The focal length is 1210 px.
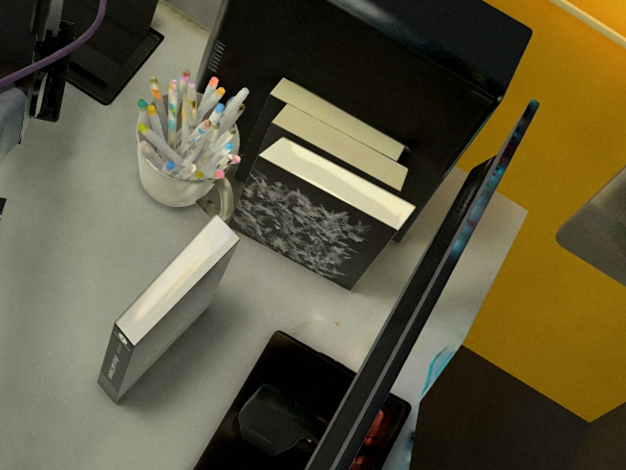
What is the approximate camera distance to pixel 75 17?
1461 mm

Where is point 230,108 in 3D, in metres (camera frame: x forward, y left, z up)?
(1.272, 0.086, 0.132)

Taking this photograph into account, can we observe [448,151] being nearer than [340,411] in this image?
No

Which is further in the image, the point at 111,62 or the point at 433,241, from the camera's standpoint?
the point at 111,62

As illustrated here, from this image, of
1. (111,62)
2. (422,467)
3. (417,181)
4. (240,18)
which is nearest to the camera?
(240,18)

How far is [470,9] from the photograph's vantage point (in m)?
1.138

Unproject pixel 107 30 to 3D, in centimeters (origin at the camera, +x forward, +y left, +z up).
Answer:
(145.3, 24.4, 24.3)

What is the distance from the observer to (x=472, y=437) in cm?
213.7

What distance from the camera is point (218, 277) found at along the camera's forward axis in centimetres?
121.3

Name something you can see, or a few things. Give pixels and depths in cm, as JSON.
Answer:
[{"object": "black rectangular tray", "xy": [78, 75], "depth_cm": 139.1}, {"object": "black monitor stand", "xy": [263, 452], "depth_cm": 125.7}, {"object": "white mug", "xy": [149, 177], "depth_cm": 129.7}]

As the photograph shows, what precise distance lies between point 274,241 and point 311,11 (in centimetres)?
30.4

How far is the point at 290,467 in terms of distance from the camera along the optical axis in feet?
4.126

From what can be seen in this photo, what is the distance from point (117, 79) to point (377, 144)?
349 mm

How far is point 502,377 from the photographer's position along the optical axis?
2198 mm

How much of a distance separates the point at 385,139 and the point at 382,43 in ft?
0.446

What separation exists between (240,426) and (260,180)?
25.0 centimetres

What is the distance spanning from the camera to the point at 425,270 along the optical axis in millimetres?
1046

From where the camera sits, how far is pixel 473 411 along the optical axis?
7.079ft
